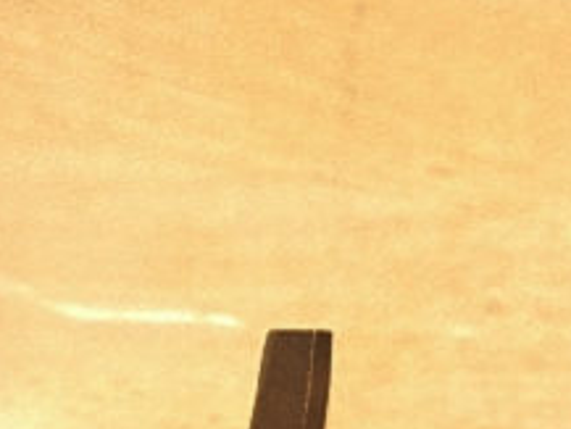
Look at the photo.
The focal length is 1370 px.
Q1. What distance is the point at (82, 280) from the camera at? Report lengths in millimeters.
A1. 259 mm

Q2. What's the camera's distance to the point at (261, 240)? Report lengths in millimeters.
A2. 256 mm

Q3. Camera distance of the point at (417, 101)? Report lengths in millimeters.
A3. 247 mm

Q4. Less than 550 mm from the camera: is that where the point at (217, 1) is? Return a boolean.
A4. true

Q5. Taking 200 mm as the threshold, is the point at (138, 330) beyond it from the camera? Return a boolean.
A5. true

